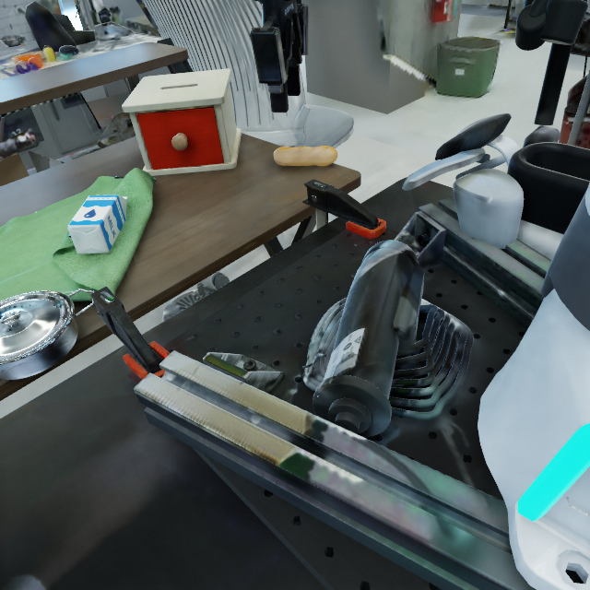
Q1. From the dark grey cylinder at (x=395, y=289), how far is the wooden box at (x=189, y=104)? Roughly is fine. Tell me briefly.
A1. Around 47cm.

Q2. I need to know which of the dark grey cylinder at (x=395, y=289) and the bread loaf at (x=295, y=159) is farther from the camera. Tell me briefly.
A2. I'd go with the bread loaf.

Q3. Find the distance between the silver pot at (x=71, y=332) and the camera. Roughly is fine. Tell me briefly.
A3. 45cm or so.

